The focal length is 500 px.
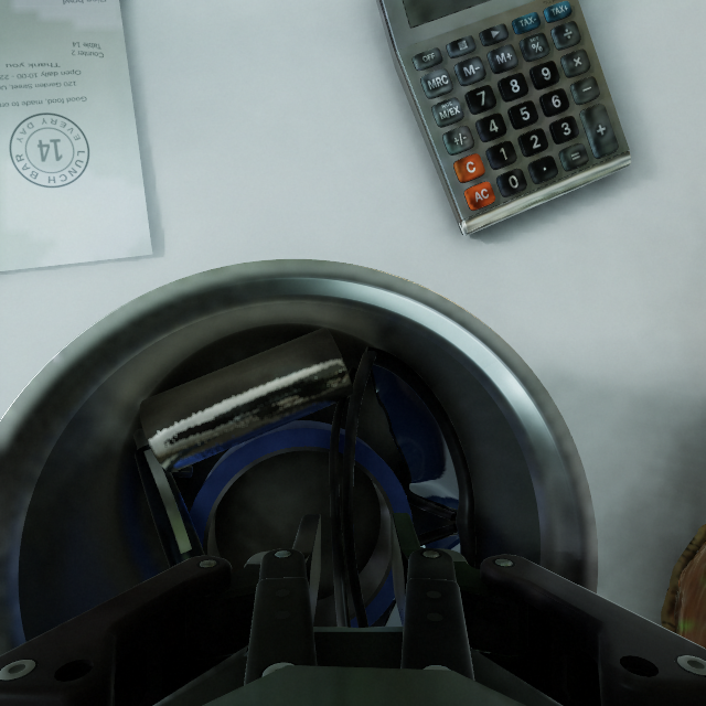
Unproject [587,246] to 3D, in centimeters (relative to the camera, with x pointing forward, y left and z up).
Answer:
(26.5, -12.5, 5.7)

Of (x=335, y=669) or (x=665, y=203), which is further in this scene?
(x=665, y=203)

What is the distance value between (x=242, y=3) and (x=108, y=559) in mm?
255

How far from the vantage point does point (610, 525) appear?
0.269 meters

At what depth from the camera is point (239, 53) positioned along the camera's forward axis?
0.237 meters

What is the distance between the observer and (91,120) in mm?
225

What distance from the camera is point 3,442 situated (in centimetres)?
12.1

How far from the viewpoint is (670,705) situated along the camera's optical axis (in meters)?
0.081

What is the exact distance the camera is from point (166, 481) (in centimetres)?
19.6

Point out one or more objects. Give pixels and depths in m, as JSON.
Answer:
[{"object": "sunglasses", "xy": [416, 419], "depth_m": 0.223}, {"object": "grey calculator", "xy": [480, 105], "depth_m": 0.238}, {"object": "silver cylinder", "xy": [202, 434], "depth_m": 0.193}]

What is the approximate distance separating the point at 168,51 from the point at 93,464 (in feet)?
0.620

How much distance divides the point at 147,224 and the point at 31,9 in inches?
4.17

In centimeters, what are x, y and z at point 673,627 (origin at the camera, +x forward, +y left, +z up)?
(21.6, -13.9, -11.9)

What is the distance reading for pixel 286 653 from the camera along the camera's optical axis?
0.277 ft

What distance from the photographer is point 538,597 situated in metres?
0.114

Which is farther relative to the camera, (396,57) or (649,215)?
(649,215)

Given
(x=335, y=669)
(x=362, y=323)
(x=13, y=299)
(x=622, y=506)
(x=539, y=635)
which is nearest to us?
(x=335, y=669)

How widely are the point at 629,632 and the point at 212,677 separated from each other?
0.079m
